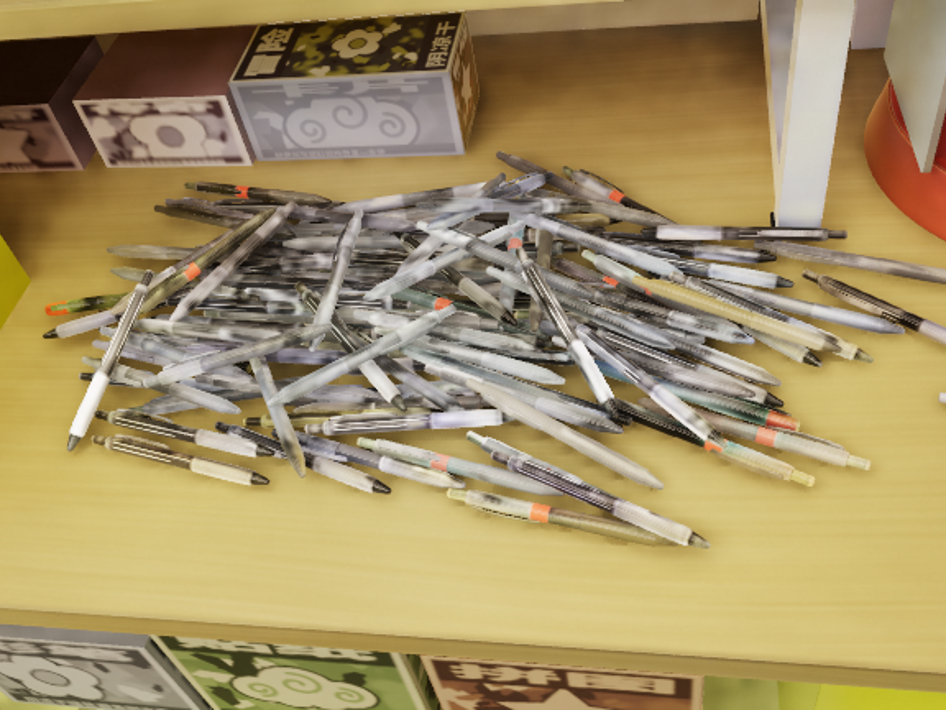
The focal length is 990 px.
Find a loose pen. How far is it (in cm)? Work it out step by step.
Pixel: (808, 234)
Endpoints: (640, 231), (847, 234)
Apparent size = sqrt((847 - 640)^2 + (234 - 231)^2) = 207 px
Actual size ≈ 14.4 cm
Distance = focal length * actual size / apparent size = 990 * 14.4 / 207 = 68.9 cm
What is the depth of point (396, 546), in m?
0.608
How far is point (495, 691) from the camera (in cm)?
79.9
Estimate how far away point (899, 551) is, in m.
0.554
